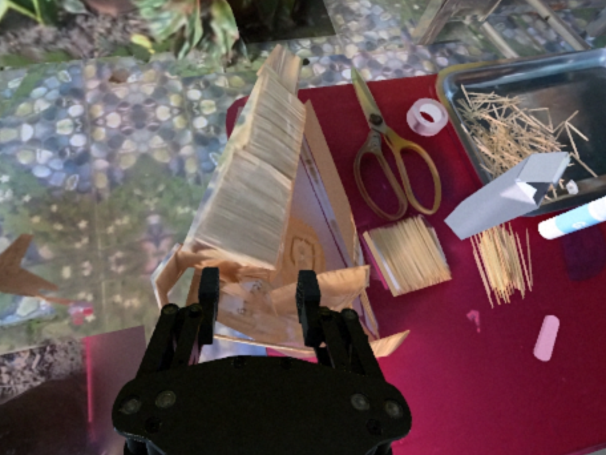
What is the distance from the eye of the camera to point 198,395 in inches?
4.07

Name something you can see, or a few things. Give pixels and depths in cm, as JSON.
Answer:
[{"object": "tape roll", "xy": [443, 115], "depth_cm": 44.1}, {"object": "parallel wooden sticks", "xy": [415, 269], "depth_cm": 36.6}, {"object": "white carton", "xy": [473, 220], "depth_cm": 37.8}]

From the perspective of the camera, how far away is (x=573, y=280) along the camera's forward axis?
1.362 ft

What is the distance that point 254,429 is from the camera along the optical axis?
0.323 ft

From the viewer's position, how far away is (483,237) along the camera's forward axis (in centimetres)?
40.8

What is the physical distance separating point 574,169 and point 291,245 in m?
0.371

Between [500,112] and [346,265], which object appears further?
[500,112]

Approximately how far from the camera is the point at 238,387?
10.8 cm

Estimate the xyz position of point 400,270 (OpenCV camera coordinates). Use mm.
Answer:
(93, 43, 361)

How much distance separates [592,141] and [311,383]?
1.799 feet

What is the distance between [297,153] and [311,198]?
71 mm

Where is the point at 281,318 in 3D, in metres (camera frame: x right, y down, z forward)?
(-0.024, 0.086, 0.326)

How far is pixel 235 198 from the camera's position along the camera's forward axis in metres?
0.264

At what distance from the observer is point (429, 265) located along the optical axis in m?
0.371

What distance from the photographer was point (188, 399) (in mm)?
102

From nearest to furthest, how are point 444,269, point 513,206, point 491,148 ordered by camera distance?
point 513,206 < point 444,269 < point 491,148

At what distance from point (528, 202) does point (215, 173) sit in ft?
0.878

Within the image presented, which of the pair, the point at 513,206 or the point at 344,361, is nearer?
the point at 344,361
